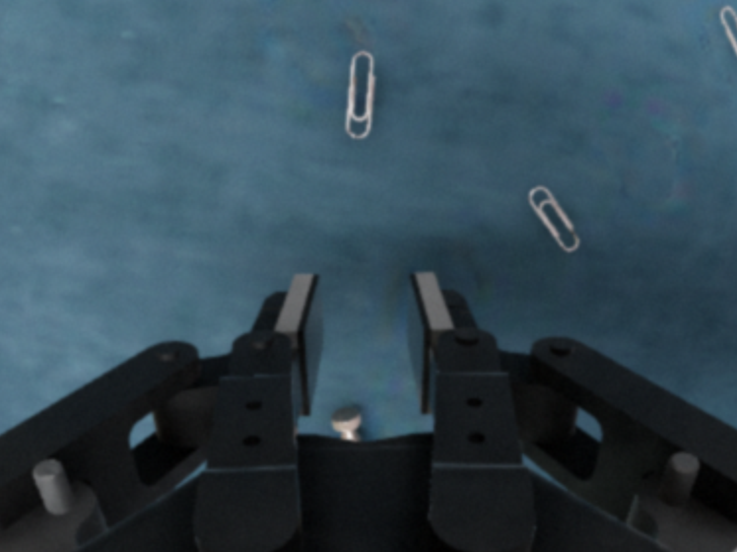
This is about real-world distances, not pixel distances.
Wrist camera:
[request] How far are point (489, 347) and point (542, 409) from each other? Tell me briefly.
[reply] Somewhere around 16 millimeters.
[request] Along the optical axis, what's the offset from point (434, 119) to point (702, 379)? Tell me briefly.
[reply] Around 41 millimeters, I think.
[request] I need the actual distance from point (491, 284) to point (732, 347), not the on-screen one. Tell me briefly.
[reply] Roughly 120 millimeters in a straight line.
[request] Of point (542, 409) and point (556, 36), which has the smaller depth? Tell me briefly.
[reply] Point (542, 409), it seems.
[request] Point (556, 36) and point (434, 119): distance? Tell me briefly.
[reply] Around 51 millimeters.
